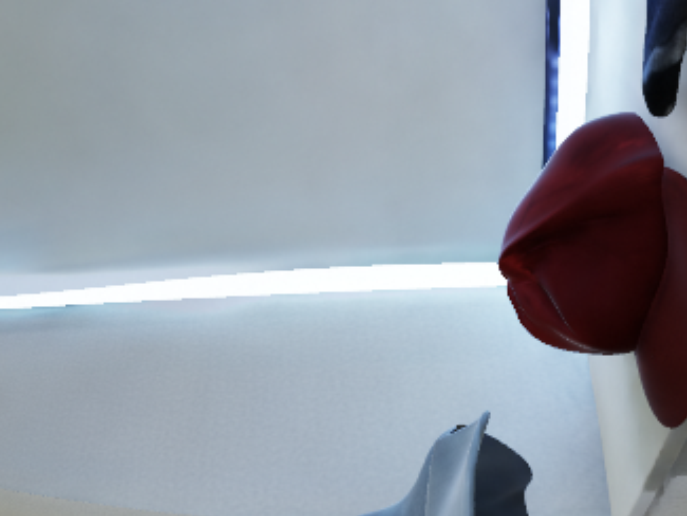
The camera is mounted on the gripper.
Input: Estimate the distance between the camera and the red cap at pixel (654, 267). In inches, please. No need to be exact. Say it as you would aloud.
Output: fourteen inches
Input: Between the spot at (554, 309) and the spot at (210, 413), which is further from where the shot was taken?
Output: the spot at (210, 413)
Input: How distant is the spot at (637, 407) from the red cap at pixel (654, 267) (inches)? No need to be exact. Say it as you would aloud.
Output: six inches
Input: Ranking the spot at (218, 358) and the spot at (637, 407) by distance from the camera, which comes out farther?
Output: the spot at (218, 358)
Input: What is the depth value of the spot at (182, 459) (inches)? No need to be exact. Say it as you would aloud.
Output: twenty-six inches
